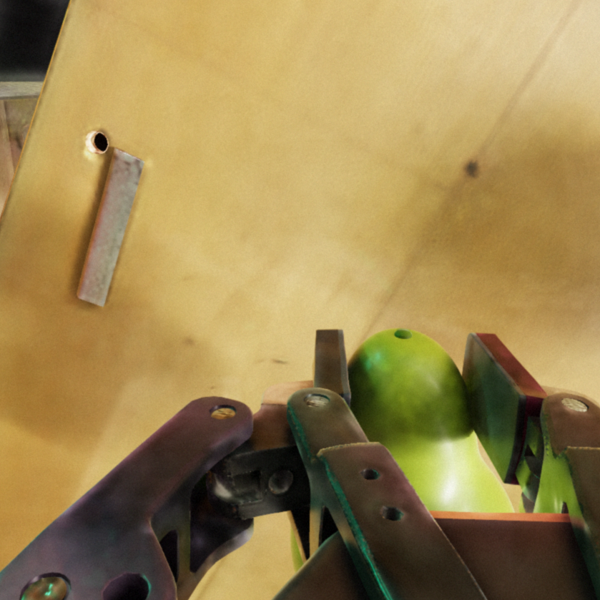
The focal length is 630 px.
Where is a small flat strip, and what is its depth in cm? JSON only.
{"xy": [104, 252], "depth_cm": 23.0}
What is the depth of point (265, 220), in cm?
22.7
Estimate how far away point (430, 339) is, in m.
0.159
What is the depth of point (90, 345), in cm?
25.1
